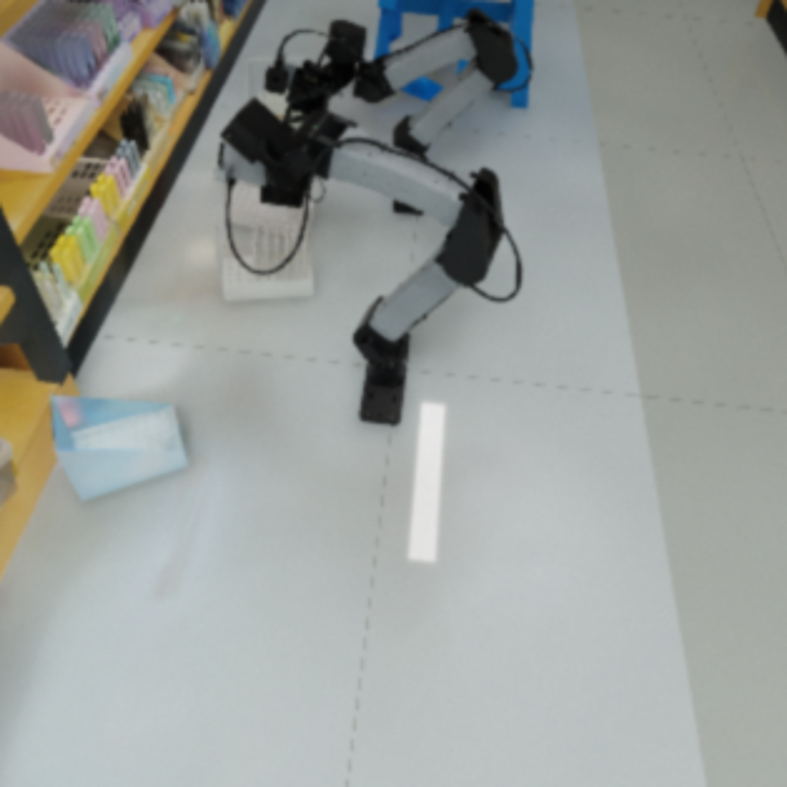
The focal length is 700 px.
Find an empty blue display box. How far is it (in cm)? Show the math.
Location: (119, 444)
Opposite edges: (103, 399), (131, 483)
Span in pixels = sqrt((131 - 103)**2 + (483 - 399)**2) = 89 px
Physical span ~ 13.5 cm
Distance from the camera = focal length * physical span / span in pixels = 700 * 13.5 / 89 = 106.2 cm
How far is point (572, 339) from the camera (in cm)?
131.9
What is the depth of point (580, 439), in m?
1.171
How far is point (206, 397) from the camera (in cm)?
119.1
